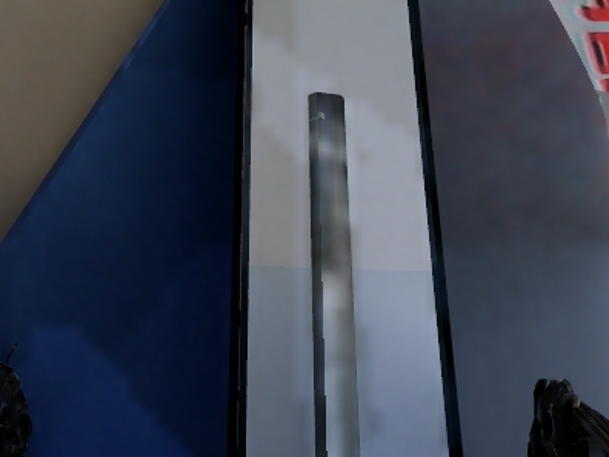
Tell me how far into the scene point [62, 353] sits, measured from the camera. (in cm) Use a full sentence.
=> The camera sees point [62, 353] at a depth of 11.6 centimetres.
Point [599, 400]: less than 10 centimetres from camera?
=> no
Distance, point [74, 317] to point [149, 59], in cm? Use a full sentence.
=> From point [74, 317] to point [149, 59] it is 4.6 centimetres.
Quick check: how far is point [62, 353] from point [599, 400], in cm? Use a full sentence.
=> The distance from point [62, 353] to point [599, 400] is 13.9 centimetres.
I want to know how far point [445, 14] is from the camera. (in cm) Use a full sentence.
=> The distance from the camera to point [445, 14] comes out to 14.7 centimetres.
Camera distance of point [296, 66], in cm? Use a full sentence.
=> Measured from the camera, point [296, 66] is 12.0 centimetres away.
What's the depth of point [74, 317] in this frame, in cm? Use a full sentence.
=> Relative to the camera, point [74, 317] sits at a depth of 11.9 centimetres.
Report the depth value at point [471, 179]. (in cm) Use a full sentence.
=> Seen from the camera, point [471, 179] lies at a depth of 13.8 centimetres.
